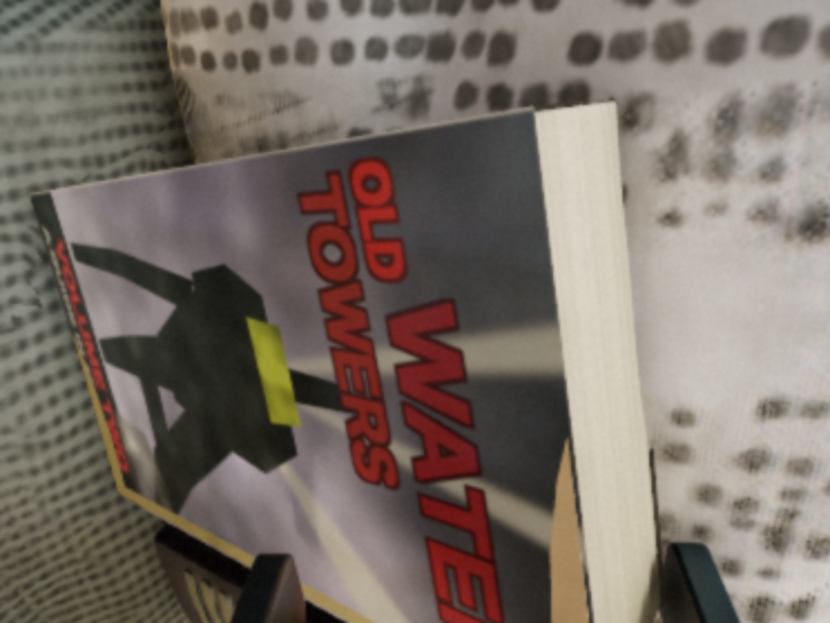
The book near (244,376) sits 2.5 in from the gripper's fingertips.
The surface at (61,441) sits 5.6 in from the gripper's fingertips.
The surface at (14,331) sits 6.0 in from the gripper's fingertips.
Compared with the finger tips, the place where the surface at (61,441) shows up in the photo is higher.
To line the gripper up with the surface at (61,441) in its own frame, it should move 5.2 in left and 0.6 in down.
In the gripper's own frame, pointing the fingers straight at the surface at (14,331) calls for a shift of 5.5 in left and 0.8 in up.
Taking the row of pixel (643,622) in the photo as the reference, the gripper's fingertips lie above it.
